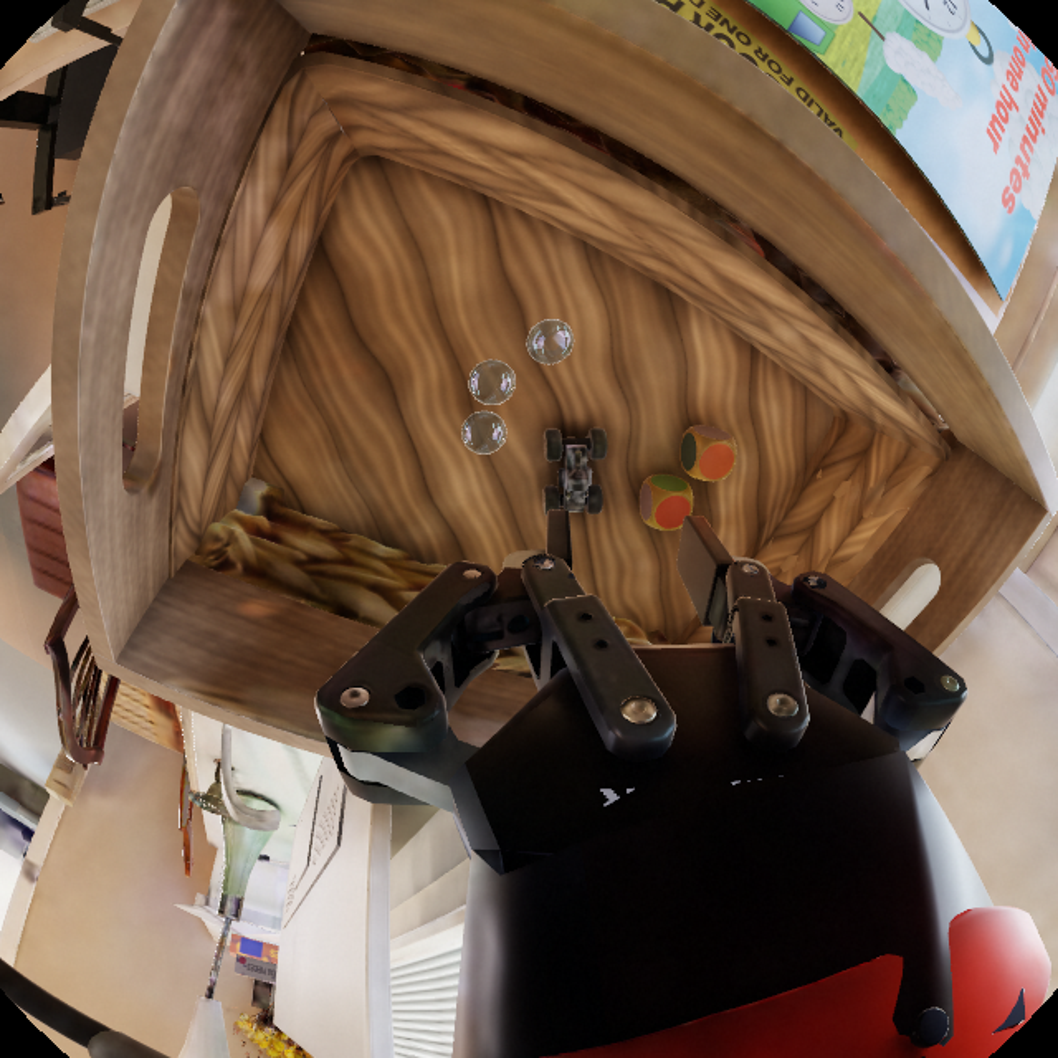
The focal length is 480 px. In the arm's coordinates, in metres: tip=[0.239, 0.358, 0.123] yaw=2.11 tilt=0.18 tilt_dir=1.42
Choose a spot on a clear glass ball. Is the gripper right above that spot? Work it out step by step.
Clear glass ball: at (486, 430)
Going straight down, the gripper lands at: (594, 476)
Gap right in the image ≈ -0.047 m
Gap up in the image ≈ 0.025 m
Image right, in the arm's axes = (cos(yaw), sin(yaw)) = (cos(2.11), sin(2.11)) = (-0.513, 0.858)
Image up, in the arm's axes = (-sin(yaw), cos(yaw)) = (-0.858, -0.513)
Move = gap right × image right + gap up × image up = -0.047 × (-0.513, 0.858) + 0.025 × (-0.858, -0.513) = (0.003, -0.053) m
Target = tip + move = (0.239, 0.358) + (0.003, -0.053) = (0.242, 0.305) m
Distance to move = √(0.003² + (-0.053)²) = 0.053 m
Lined up (within 0.02 m)? 0.053 ≥ 0.02, so no
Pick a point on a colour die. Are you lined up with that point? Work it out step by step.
Colour die: at (668, 498)
Going straight down, the gripper lands at: (594, 476)
Gap right in the image ≈ 0.028 m
Gap up in the image ≈ -0.002 m
Image right, in the arm's axes = (cos(yaw), sin(yaw)) = (cos(2.11), sin(2.11)) = (-0.513, 0.858)
Image up, in the arm's axes = (-sin(yaw), cos(yaw)) = (-0.858, -0.513)
Move = gap right × image right + gap up × image up = 0.028 × (-0.513, 0.858) + (-0.002) × (-0.858, -0.513) = (-0.013, 0.025) m
Target = tip + move = (0.239, 0.358) + (-0.013, 0.025) = (0.226, 0.383) m
Distance to move = √((-0.013)² + 0.025²) = 0.028 m
Lined up (within 0.02 m)? 0.028 ≥ 0.02, so no
